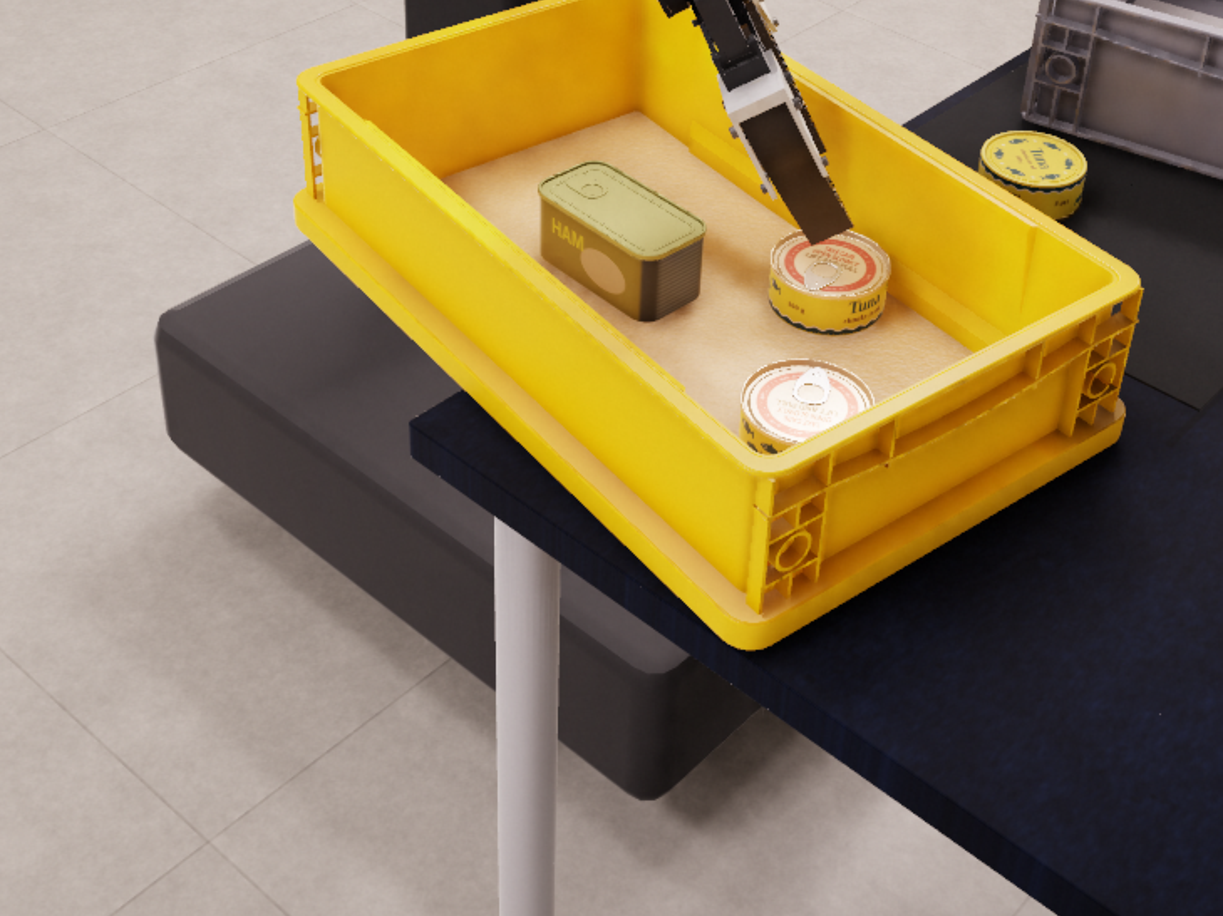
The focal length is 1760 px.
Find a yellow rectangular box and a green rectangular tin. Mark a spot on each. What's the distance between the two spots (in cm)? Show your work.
Yellow rectangular box: at (1029, 300), depth ≈ 100.4 cm
Green rectangular tin: at (652, 248), depth ≈ 103.4 cm
Offset across the image ≈ 21.9 cm
Depth offset = 103.4 − 100.4 = 3.0 cm
Distance = √(offset across the image² + depth offset²) = √(21.9² + 3.0²) = 22.1 cm
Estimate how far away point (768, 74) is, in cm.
91.5
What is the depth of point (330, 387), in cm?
175.5
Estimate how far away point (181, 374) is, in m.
1.822
